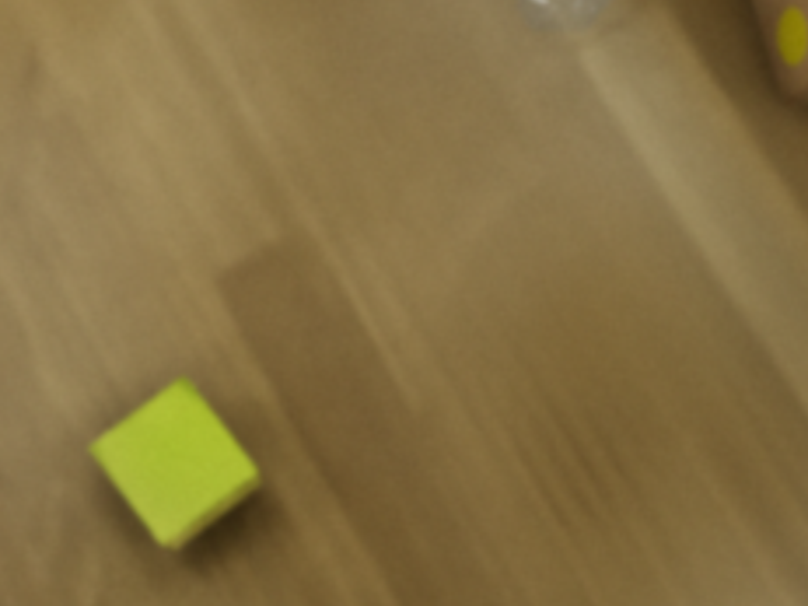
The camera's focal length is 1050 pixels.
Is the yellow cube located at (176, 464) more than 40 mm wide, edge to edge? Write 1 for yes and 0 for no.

0

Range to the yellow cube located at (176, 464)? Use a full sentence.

The photo places the yellow cube located at (176, 464) at a depth of 220 mm.

